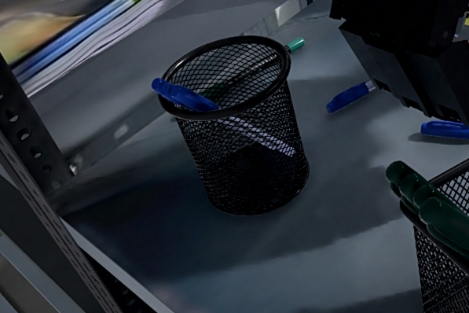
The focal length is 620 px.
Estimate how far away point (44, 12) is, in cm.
65.8
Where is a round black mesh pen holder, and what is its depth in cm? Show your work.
Location: (256, 174)
Endpoints: (206, 43), (288, 203)
Size in the image = √((288 - 206)² + (203 - 43)²) = 180 px
Real size ≈ 13.1 cm
Distance from the camera = focal length × real size / size in the image = 620 × 13.1 / 180 = 45.1 cm
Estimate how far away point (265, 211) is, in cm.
46.0
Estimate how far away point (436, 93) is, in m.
0.367
